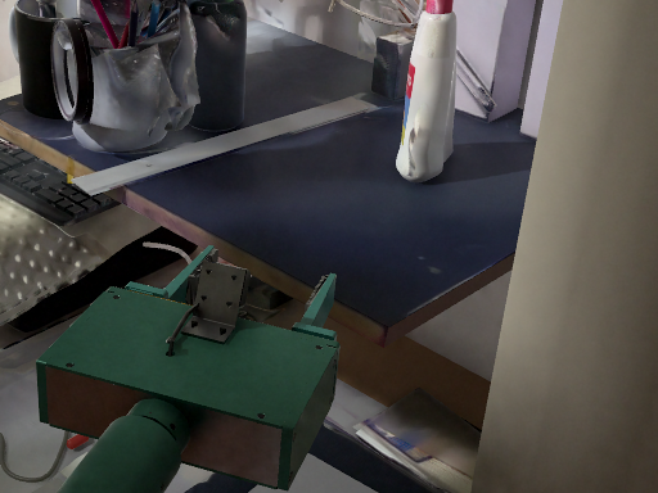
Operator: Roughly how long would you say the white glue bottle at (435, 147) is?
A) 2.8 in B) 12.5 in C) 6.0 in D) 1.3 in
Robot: C)
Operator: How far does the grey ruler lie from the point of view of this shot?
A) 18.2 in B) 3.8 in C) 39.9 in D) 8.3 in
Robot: C)
